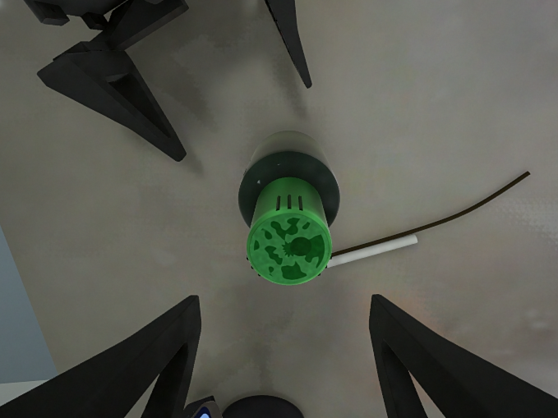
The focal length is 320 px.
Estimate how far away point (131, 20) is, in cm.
18.7
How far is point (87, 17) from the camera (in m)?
0.185
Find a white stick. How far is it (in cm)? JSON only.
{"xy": [385, 247], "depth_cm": 28.1}
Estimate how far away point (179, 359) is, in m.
0.095
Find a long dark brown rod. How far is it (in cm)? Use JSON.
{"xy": [473, 207], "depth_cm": 27.7}
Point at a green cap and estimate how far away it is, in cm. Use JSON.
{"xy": [288, 221], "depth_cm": 13.2}
